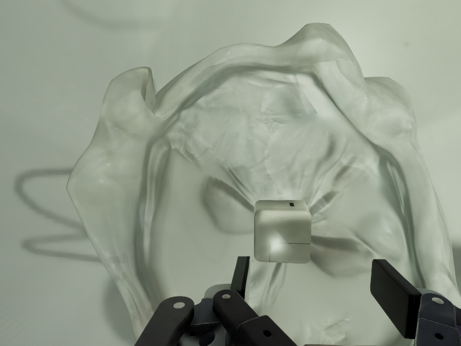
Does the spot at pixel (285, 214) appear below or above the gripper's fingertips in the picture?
above
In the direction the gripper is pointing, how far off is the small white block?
1.5 inches
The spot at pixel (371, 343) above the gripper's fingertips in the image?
no
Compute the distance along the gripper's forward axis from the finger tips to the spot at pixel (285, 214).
1.5 inches
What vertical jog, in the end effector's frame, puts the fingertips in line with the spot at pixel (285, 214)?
up by 0.8 inches
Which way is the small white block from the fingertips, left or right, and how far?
left by 0.6 inches
